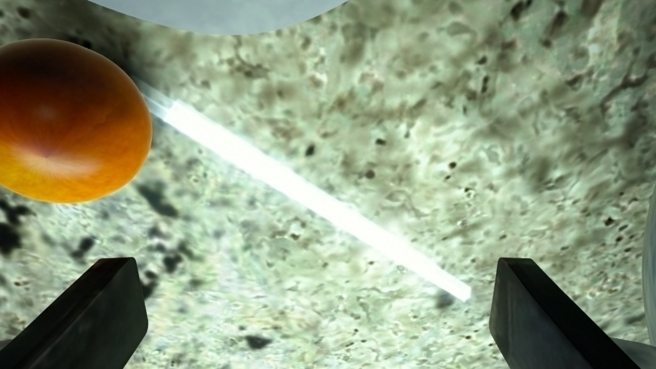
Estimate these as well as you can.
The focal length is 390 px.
(1) According to the camera on the gripper, do we move up or down to point at the round orange fruit?
A: up B: down
Solution: A
(2) How far does the camera sit from the round orange fruit?
A: 89 millimeters B: 197 millimeters C: 133 millimeters
Solution: C
(3) Verify: TCP axis passes within 50 millimeters of pixel (557, 28).
A: Yes B: No
Solution: B
